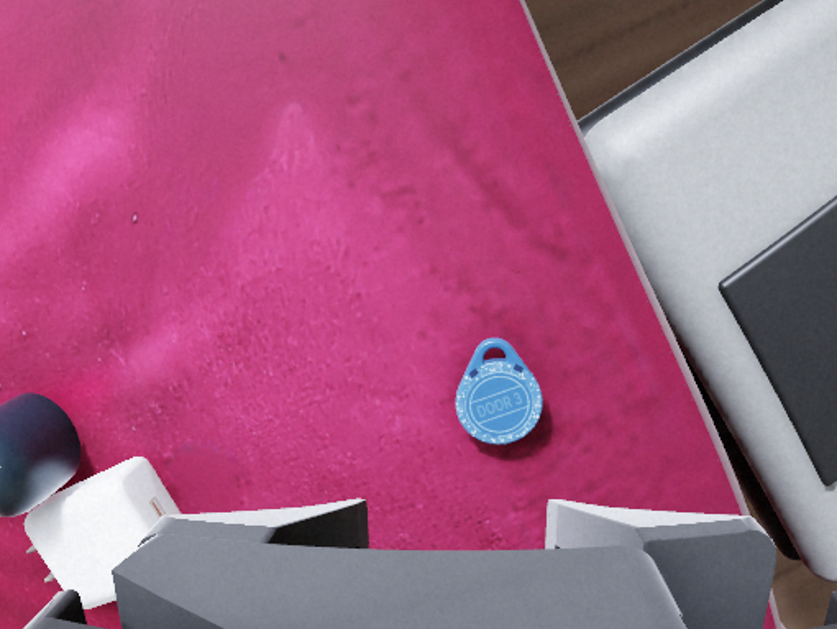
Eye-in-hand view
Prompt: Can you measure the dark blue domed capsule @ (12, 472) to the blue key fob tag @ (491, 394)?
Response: 6.1 inches

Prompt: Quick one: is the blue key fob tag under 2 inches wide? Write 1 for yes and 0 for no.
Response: 1

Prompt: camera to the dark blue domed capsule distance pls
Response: 7.3 inches

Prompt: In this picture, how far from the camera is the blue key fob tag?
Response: 8.5 inches

